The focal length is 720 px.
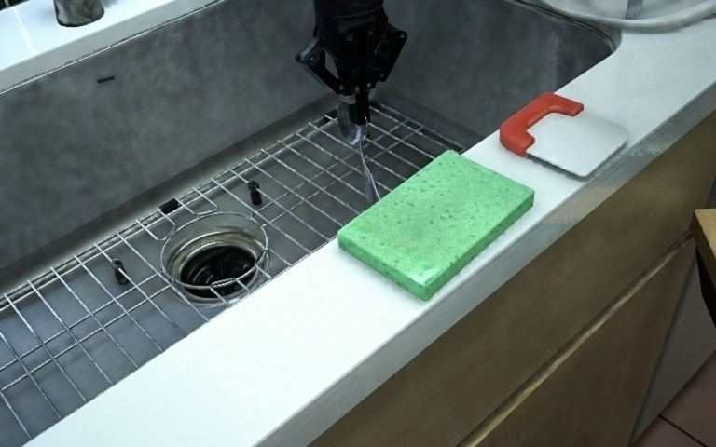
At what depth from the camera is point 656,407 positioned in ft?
4.02

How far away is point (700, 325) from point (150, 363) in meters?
0.99

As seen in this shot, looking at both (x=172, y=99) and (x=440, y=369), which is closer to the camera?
(x=440, y=369)

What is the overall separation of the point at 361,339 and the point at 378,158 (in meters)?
0.55

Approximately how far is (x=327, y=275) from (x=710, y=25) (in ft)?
1.51

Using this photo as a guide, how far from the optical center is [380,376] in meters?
0.44

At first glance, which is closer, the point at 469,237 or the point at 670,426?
the point at 469,237

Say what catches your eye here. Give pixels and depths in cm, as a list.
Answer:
- green sponge [391, 231]: 46.9 cm
- silver spoon [354, 131]: 81.2 cm
- sink grid [254, 197]: 89.1 cm

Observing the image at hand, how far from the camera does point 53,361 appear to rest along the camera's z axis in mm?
738

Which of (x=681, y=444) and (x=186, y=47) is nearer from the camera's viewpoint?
(x=186, y=47)

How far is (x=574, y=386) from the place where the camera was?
788mm

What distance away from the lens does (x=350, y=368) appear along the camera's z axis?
41.1 cm

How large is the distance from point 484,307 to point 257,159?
1.610 feet

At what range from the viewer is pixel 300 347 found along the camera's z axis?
424mm

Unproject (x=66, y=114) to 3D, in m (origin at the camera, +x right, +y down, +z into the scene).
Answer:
(-0.310, -0.117, 0.764)

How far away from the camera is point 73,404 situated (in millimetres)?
697

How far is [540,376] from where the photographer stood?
708 mm

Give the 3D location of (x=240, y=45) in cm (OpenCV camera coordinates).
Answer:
(-14.3, -21.8, 87.6)
